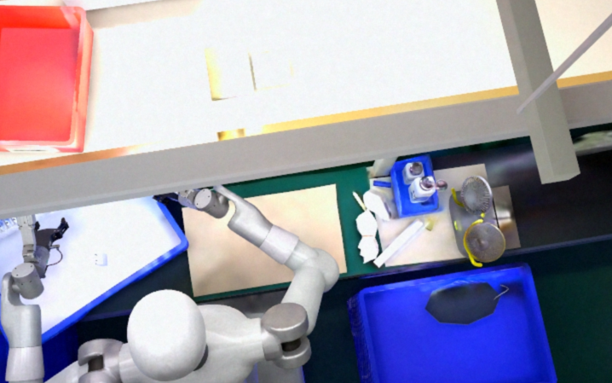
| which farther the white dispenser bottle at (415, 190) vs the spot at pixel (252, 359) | white dispenser bottle at (415, 190) |
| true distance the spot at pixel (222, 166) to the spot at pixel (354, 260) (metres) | 1.26 |
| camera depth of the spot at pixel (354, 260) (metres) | 2.00 |
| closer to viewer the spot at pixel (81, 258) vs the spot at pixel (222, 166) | spot at pixel (222, 166) |
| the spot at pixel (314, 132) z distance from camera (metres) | 0.80 |
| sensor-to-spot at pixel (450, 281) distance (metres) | 2.21 |
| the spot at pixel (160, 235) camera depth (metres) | 2.00 |
